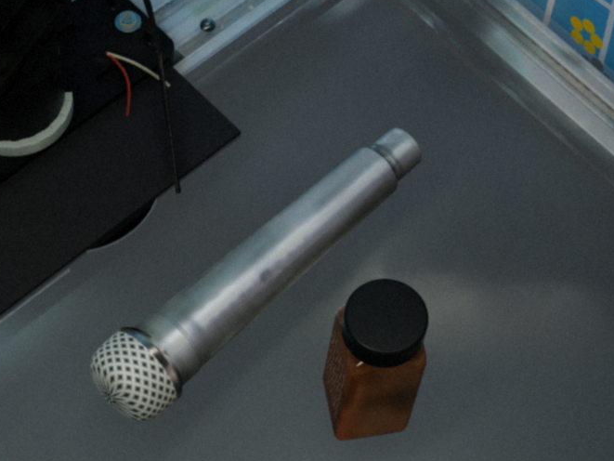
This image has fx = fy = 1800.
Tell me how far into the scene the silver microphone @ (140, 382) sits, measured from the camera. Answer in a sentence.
From where the picture was taken, the silver microphone @ (140, 382) is about 36.7 in away.
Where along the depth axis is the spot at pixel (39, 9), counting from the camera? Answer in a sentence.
The spot at pixel (39, 9) has a depth from the camera of 39.5 in.
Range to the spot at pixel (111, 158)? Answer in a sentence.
The picture puts the spot at pixel (111, 158) at a depth of 41.2 in.
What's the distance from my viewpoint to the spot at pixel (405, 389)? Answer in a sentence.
The distance from the camera to the spot at pixel (405, 389) is 36.5 in.
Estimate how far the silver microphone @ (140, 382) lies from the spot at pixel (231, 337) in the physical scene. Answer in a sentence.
A straight line from the spot at pixel (231, 337) to the silver microphone @ (140, 382) would be 2.5 in long.
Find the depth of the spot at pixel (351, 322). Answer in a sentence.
The estimated depth of the spot at pixel (351, 322) from the camera is 35.2 in.
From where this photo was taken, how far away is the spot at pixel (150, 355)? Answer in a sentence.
As far as I can tell, the spot at pixel (150, 355) is 36.8 in from the camera.
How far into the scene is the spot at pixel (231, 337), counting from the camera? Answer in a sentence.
As far as I can tell, the spot at pixel (231, 337) is 38.3 in from the camera.
